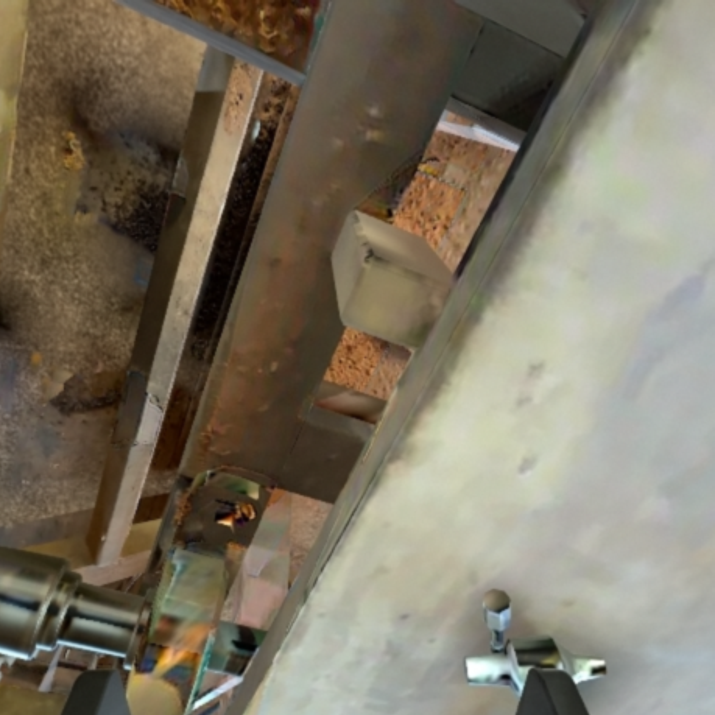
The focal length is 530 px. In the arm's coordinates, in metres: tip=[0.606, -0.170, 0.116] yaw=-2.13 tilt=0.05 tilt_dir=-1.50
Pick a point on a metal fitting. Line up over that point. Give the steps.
Metal fitting: pixel (41, 606)
Going straight down, the gripper lands at: (304, 346)
Gap right in the picture ≈ -0.139 m
Gap up in the picture ≈ -0.130 m
Picture right, in the arm's axes = (cos(yaw), sin(yaw)) = (cos(-2.13), sin(-2.13)) = (-0.531, -0.848)
Picture up, in the arm's axes = (-sin(yaw), cos(yaw)) = (0.848, -0.531)
Move = gap right × picture right + gap up × picture up = -0.139 × (-0.531, -0.848) + (-0.130) × (0.848, -0.531) = (-0.036, 0.187) m
Target = tip + move = (0.606, -0.170) + (-0.036, 0.187) = (0.570, 0.017) m
Length of the move = √((-0.036)² + 0.187²) = 0.190 m
Lined up to begin with (within 0.02 m)? 0.190 ≥ 0.02, so no
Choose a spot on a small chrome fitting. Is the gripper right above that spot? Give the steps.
Small chrome fitting: pixel (533, 651)
Going straight down, the gripper lands at: (304, 346)
Gap right in the picture ≈ 0.085 m
Gap up in the picture ≈ -0.086 m
Picture right, in the arm's axes = (cos(yaw), sin(yaw)) = (cos(-2.13), sin(-2.13)) = (-0.531, -0.848)
Picture up, in the arm's axes = (-sin(yaw), cos(yaw)) = (0.848, -0.531)
Move = gap right × picture right + gap up × picture up = 0.085 × (-0.531, -0.848) + (-0.086) × (0.848, -0.531) = (-0.118, -0.026) m
Target = tip + move = (0.606, -0.170) + (-0.118, -0.026) = (0.488, -0.196) m
Length of the move = √((-0.118)² + (-0.026)²) = 0.121 m
Lined up (within 0.02 m)? 0.121 ≥ 0.02, so no
